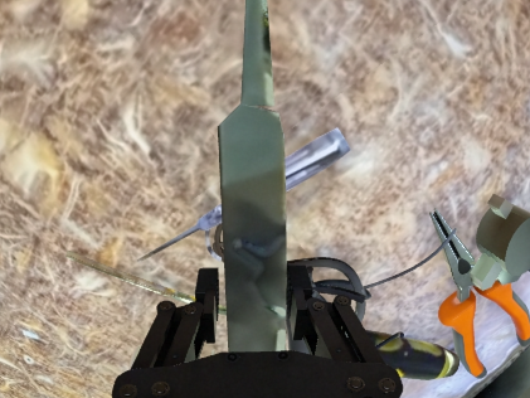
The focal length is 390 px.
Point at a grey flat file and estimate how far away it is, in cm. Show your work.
Pixel: (241, 178)
Endpoints: (219, 161), (284, 158)
Size in the image = sqrt((284 - 219)**2 + (161 - 158)**2) = 65 px
True size ~ 2.5 cm
Distance = focal length * true size / size in the image = 390 * 2.5 / 65 = 15.0 cm
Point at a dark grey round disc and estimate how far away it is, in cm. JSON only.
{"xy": [505, 248], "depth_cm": 16.8}
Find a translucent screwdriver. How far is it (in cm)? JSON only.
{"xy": [327, 155], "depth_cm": 17.4}
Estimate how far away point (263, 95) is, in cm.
14.0
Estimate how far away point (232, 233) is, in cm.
15.8
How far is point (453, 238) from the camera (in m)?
0.185
